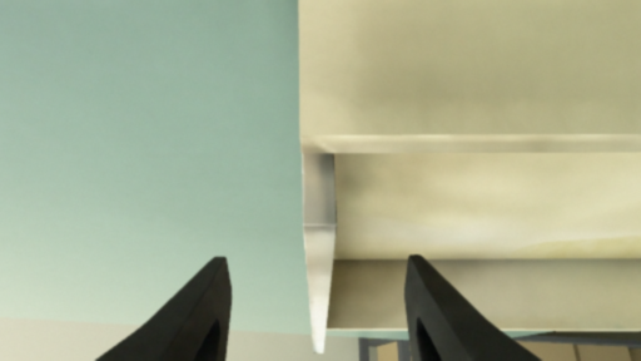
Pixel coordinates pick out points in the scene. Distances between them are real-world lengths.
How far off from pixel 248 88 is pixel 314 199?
8.5 centimetres

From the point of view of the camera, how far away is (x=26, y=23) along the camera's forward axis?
0.127 metres

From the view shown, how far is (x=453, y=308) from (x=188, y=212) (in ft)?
0.645

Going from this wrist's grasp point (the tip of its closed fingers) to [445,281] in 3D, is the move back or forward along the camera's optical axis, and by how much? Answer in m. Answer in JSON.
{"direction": "back", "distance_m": 0.020}

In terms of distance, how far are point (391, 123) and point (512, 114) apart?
0.071ft

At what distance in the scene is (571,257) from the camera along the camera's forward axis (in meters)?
0.296

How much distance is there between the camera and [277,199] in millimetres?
239

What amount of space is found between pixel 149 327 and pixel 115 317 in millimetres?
558

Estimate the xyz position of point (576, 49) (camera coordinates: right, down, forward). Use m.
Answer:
(0.049, -0.025, 0.087)

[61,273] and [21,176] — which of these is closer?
[21,176]

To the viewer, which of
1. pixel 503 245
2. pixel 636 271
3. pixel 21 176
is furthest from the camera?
pixel 636 271

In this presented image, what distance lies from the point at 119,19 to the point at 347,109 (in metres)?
0.082

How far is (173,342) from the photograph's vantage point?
75 millimetres

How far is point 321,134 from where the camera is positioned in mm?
79

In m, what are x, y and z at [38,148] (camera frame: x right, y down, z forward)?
(-0.118, -0.013, 0.190)

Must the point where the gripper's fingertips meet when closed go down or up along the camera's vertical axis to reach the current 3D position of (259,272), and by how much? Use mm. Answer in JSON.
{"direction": "down", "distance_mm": 52}

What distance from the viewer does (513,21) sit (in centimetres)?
9.0

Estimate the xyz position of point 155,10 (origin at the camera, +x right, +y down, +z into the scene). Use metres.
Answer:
(-0.044, -0.046, 0.123)

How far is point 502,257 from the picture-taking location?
0.970 ft

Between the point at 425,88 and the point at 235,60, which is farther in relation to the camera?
the point at 235,60

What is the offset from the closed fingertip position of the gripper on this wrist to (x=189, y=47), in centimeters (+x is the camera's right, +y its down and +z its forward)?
(-3.8, -6.3, 2.0)

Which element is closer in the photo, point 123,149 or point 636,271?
point 123,149

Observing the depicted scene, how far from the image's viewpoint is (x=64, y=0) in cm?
12.0

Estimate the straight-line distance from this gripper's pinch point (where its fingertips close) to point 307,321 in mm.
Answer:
508

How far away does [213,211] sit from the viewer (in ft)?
0.829

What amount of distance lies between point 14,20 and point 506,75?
5.07 inches

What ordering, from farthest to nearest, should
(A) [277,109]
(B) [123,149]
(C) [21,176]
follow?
(C) [21,176], (B) [123,149], (A) [277,109]
